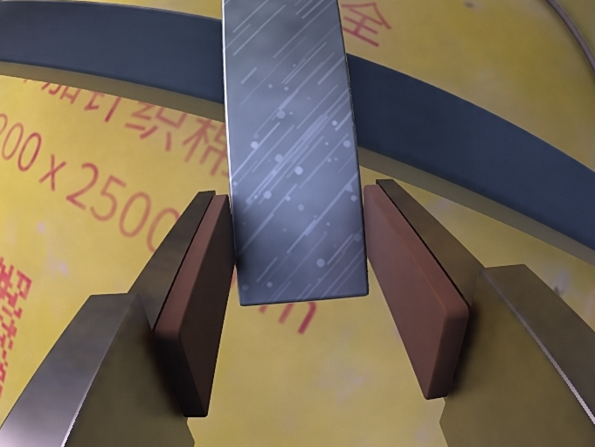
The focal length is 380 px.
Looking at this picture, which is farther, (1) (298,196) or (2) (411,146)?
(2) (411,146)

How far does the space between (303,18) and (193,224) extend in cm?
5.7

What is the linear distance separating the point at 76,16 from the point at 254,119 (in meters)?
0.098

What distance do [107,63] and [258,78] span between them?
0.223ft

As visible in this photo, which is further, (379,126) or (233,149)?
(379,126)

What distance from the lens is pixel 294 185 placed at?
8.2 cm

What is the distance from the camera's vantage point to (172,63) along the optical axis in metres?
0.114

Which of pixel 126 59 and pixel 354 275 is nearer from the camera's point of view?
pixel 354 275

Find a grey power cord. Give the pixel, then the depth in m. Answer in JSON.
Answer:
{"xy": [567, 19], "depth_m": 0.221}

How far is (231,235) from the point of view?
0.081m

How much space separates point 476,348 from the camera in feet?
0.120

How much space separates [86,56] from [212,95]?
52mm

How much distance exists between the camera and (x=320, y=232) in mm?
82

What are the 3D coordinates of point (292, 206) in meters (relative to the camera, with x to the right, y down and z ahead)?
(-0.001, -0.004, 0.082)

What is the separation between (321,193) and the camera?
0.082 metres

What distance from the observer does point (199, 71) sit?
11.4 centimetres

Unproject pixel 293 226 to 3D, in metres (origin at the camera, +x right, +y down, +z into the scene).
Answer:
(-0.001, 0.001, 0.082)

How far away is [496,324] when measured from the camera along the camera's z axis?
32 mm
